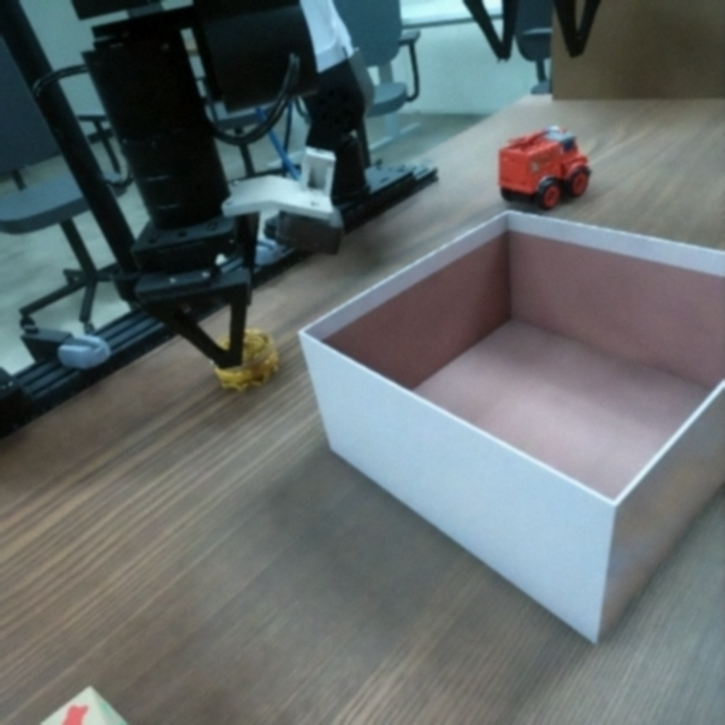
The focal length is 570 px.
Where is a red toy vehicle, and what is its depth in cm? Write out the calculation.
Location: (540, 153)
Edges: (497, 184), (586, 158)
Apparent size = √((586 - 497)² + (184 - 158)²) = 93 px
Physical size ≈ 9.8 cm
Depth = focal length × physical size / apparent size = 570 × 9.8 / 93 = 60.1 cm
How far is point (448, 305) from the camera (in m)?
0.393
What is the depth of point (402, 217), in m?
0.670
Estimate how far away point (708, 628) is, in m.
0.240
